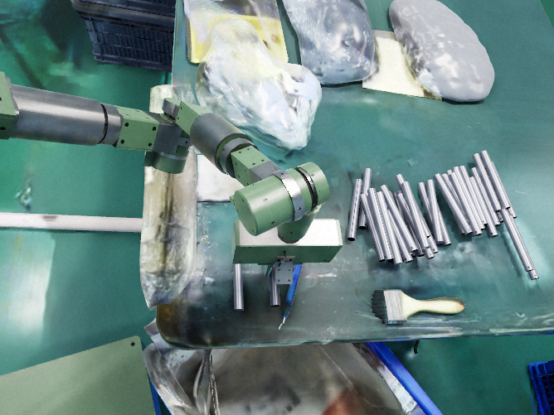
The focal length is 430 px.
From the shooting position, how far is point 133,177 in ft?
5.607

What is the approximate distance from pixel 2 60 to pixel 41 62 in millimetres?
153

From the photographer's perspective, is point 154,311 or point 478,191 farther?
point 154,311

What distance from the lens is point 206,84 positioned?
86.7 centimetres

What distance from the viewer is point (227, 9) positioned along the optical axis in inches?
41.90

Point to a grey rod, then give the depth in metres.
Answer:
[395, 244], 0.770 metres

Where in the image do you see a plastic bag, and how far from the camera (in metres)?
(235,58), 0.880 metres

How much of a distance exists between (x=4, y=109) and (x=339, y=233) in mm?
447

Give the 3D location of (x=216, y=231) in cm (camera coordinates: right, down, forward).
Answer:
(-11.2, 4.5, 79.0)

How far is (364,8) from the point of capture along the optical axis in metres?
1.043

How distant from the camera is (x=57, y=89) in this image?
6.055 ft

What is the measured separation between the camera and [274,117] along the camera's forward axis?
855 millimetres

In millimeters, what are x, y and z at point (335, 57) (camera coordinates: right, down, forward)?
(132, -338, 968)

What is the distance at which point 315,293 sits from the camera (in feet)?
2.507

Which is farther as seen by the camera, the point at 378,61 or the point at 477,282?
the point at 378,61

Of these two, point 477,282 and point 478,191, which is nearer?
point 477,282

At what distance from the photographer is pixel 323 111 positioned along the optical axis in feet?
3.171

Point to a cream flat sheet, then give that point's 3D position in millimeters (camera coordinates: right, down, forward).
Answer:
[387,74], at (272, -325, 1050)

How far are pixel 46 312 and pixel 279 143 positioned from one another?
3.504 feet

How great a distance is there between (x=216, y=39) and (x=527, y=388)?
161.9 centimetres
